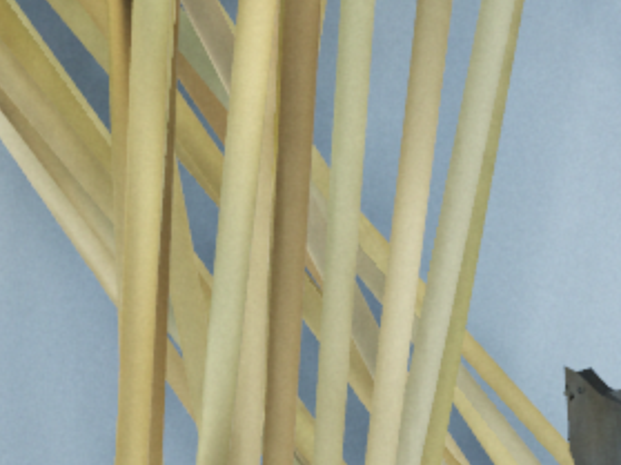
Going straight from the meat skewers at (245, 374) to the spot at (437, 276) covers 20 millimeters.
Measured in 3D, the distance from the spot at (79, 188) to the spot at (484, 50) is 44 millimeters.
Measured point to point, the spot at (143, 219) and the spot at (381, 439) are 34 millimeters apart.
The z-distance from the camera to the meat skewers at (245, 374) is 141 millimeters.
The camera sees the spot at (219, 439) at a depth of 141 millimeters.
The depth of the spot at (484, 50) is 139 millimeters.
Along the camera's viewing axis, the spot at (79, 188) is 161 millimeters out.
